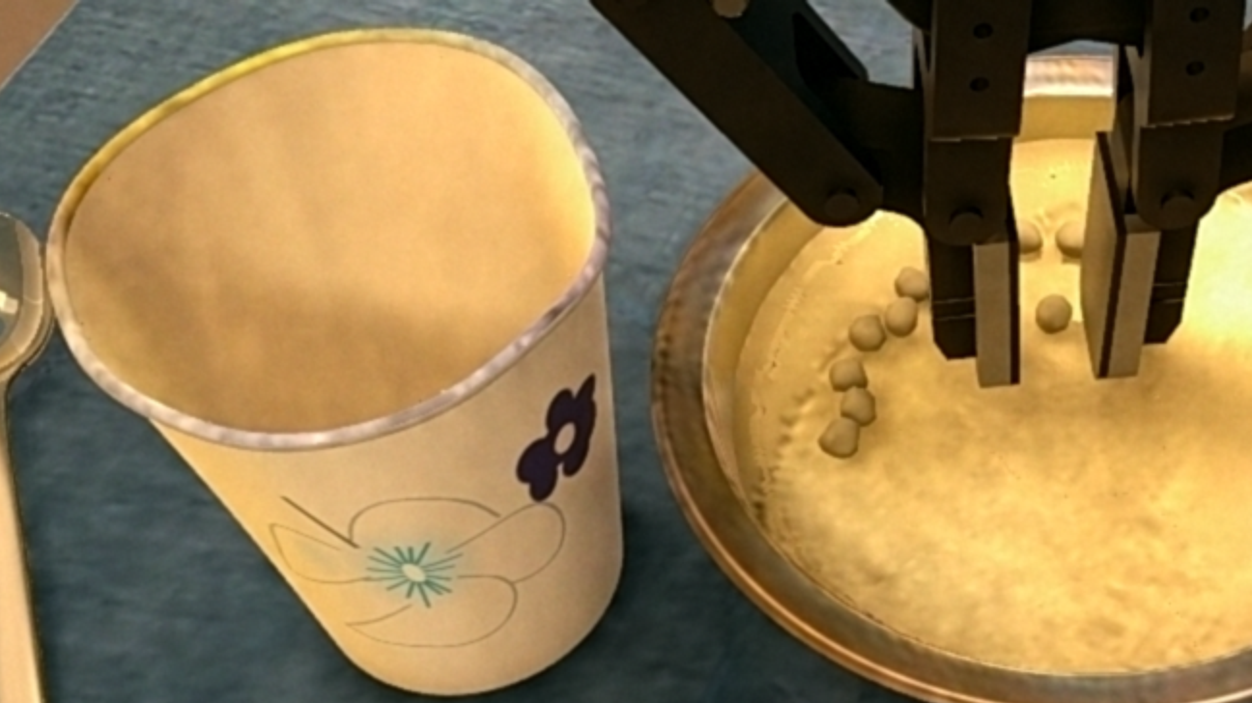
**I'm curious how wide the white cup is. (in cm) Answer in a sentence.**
In reality, the white cup is 9.6 centimetres wide.

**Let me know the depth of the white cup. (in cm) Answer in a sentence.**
The distance from the camera to the white cup comes out to 30.8 centimetres.

